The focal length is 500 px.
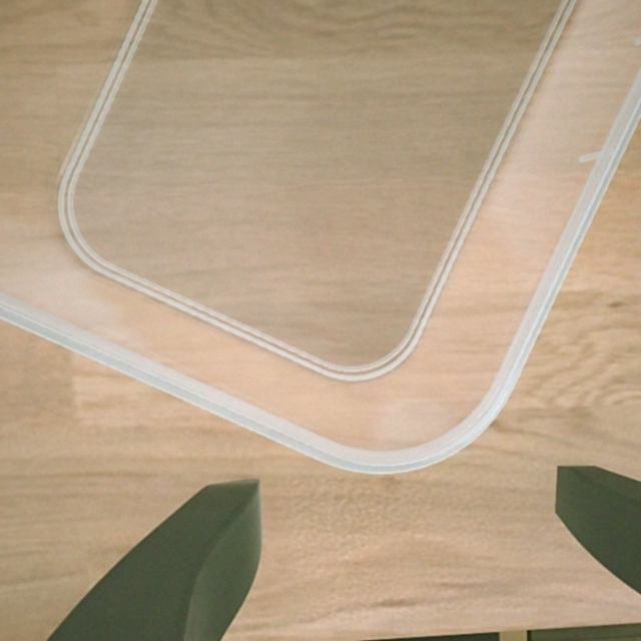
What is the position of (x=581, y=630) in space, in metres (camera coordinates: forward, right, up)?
(1.181, 0.620, -0.737)

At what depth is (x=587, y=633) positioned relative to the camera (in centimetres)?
118.2

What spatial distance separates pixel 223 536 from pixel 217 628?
1.6 cm

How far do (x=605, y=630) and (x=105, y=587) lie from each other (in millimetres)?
1487

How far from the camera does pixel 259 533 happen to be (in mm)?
120

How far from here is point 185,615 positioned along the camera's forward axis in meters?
0.073

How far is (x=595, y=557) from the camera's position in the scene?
0.121 m

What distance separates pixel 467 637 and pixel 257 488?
40.15 inches

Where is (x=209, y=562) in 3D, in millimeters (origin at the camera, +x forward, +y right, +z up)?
(90, -20, -44)

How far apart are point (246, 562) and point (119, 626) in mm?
40

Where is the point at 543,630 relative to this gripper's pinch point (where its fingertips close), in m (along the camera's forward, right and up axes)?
(1.036, 0.504, -0.684)

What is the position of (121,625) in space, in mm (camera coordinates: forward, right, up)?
(70, -28, -43)

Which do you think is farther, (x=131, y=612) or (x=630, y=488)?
(x=630, y=488)

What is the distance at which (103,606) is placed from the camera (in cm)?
7.5

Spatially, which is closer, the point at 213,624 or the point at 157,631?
the point at 157,631

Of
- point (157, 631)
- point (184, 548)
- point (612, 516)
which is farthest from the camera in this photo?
point (612, 516)

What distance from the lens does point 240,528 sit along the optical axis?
0.104 m

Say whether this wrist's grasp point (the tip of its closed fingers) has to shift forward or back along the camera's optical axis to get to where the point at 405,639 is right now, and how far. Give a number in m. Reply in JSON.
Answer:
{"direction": "forward", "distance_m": 0.782}

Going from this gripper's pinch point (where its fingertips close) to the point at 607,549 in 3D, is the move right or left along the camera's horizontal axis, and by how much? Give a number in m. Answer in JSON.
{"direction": "right", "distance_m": 0.042}

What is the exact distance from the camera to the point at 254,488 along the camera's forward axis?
11.8 cm

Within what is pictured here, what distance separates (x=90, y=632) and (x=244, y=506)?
4.2cm

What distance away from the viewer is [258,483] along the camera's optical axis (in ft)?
0.406

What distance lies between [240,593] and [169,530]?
2.2cm

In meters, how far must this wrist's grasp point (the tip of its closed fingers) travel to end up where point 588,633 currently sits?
1.392

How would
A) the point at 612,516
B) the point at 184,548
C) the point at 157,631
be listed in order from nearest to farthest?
1. the point at 157,631
2. the point at 184,548
3. the point at 612,516

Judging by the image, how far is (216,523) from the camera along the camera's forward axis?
9.9cm

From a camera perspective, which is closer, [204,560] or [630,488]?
[204,560]
